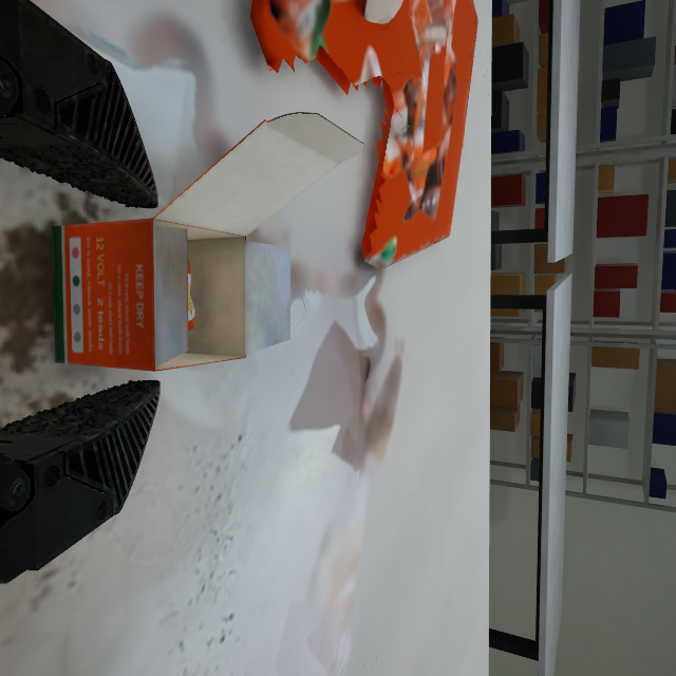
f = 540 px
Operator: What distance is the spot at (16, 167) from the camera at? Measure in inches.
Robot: about 6.9 inches
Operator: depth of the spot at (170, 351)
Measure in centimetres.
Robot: about 16.3 centimetres
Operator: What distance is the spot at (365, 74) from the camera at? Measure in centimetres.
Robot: about 38.1 centimetres
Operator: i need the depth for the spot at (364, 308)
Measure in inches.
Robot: about 17.1 inches
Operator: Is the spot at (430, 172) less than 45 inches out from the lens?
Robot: yes
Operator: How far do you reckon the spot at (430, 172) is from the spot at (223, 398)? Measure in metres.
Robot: about 0.366 metres
